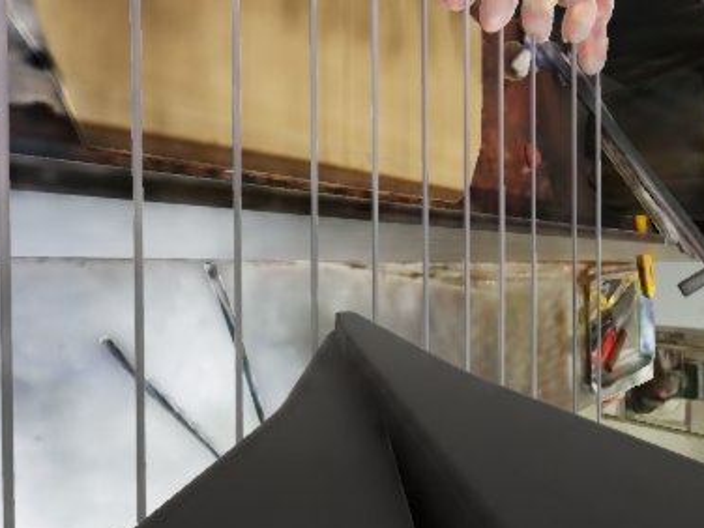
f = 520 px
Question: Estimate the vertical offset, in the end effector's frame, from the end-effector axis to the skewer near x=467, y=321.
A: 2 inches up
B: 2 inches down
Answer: B

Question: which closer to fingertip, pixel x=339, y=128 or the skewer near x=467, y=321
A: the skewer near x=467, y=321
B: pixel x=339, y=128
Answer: A

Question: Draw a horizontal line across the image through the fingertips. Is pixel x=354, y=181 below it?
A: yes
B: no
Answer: B

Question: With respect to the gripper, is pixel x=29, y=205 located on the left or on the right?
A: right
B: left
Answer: B

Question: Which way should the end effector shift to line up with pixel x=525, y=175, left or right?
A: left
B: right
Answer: B

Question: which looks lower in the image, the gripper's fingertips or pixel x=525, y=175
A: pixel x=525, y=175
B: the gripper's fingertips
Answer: B

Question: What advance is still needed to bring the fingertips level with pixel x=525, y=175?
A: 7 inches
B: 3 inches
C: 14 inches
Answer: C

